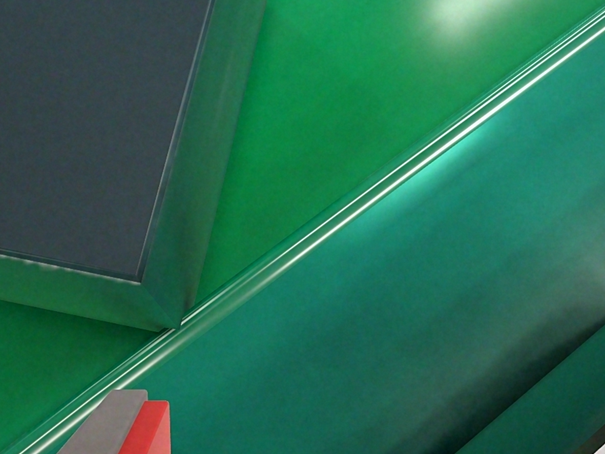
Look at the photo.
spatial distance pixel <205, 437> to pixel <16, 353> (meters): 0.060
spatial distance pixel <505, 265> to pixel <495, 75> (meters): 0.066
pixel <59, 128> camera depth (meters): 0.144
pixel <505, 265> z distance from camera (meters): 0.203
